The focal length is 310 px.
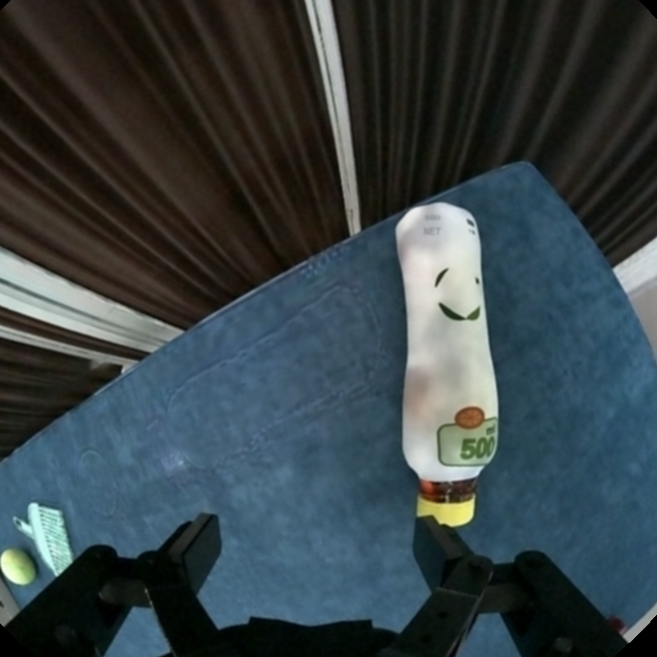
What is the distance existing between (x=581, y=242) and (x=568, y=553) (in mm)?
300

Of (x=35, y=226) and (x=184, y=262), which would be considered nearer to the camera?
(x=35, y=226)

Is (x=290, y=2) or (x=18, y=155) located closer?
(x=18, y=155)

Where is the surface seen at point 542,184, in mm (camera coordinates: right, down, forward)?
(226, -149, 243)

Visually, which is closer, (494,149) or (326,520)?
(326,520)

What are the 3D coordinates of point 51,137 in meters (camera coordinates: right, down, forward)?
(-0.248, -0.168, 0.155)

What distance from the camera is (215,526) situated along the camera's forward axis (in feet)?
0.349

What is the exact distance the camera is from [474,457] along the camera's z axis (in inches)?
6.06

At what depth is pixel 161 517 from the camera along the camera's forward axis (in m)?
0.230

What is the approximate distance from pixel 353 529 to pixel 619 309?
317 mm

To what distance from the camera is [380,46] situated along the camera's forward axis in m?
0.252

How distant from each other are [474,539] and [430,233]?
0.786 ft

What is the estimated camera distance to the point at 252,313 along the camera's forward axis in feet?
0.851

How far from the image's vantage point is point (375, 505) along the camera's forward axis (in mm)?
210

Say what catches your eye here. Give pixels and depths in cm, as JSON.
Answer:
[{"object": "white bottle", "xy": [435, 415], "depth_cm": 16.5}, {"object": "green hand brush", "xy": [50, 530], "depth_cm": 23.8}]

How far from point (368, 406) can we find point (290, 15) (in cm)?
46.7

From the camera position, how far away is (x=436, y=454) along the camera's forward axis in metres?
0.160

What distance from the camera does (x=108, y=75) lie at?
15.8 cm
